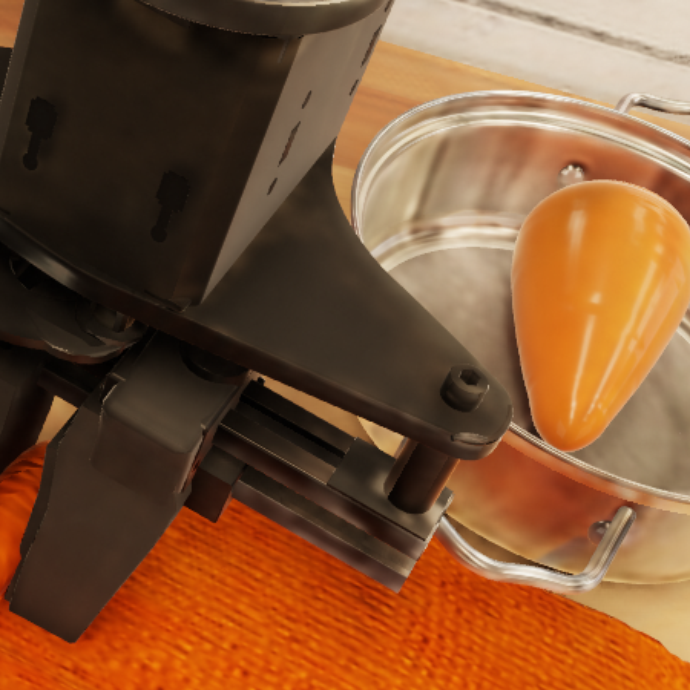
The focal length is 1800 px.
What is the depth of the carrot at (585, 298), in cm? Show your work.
True size ≈ 4.2 cm
Edges: (526, 387), (655, 193)
Size in the image = √((655 − 526)² + (387 − 193)²) = 233 px
Depth = focal length × true size ÷ size in the image = 1800 × 4.2 ÷ 233 = 32.4 cm
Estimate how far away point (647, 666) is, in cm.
27.1
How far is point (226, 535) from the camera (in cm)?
26.4
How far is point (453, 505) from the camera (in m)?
0.29
